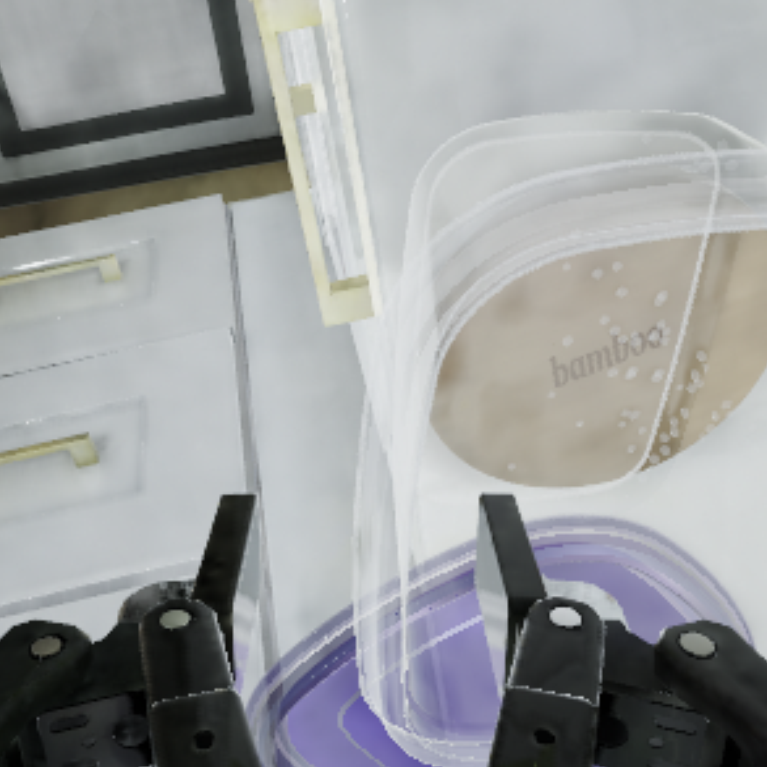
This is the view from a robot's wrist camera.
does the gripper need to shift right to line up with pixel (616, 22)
yep
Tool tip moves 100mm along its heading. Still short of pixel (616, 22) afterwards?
nope
